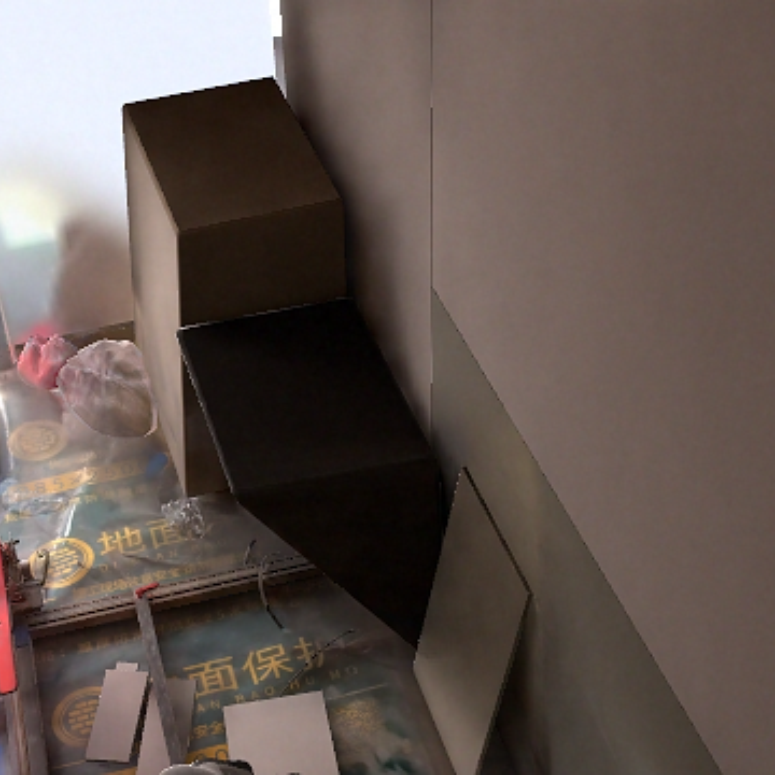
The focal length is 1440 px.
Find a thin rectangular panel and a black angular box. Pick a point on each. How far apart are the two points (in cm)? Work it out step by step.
Thin rectangular panel: pixel (455, 657), depth: about 303.1 cm
Black angular box: pixel (336, 448), depth: about 307.0 cm
Gap across the image: about 50.1 cm
Depth gap = 307.0 - 303.1 = 3.9 cm
Total distance = sqrt(gap across the image^2 + depth gap^2) = sqrt(50.1^2 + 3.9^2) = 50.3 cm
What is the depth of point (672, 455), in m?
1.915
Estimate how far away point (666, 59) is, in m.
1.690
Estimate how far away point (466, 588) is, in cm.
295.0
